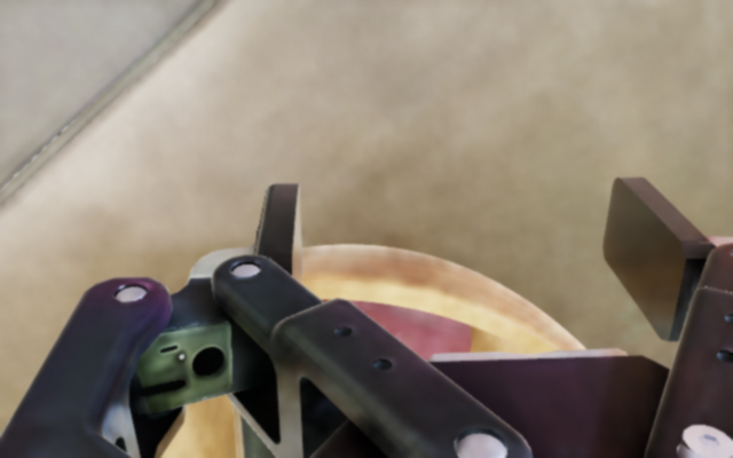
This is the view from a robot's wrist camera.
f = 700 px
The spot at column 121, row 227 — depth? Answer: about 377 mm
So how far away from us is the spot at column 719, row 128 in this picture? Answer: about 369 mm
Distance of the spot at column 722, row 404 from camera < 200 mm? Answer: yep
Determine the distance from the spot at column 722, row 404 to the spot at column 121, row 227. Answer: about 342 mm
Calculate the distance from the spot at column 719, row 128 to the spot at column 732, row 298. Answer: about 303 mm
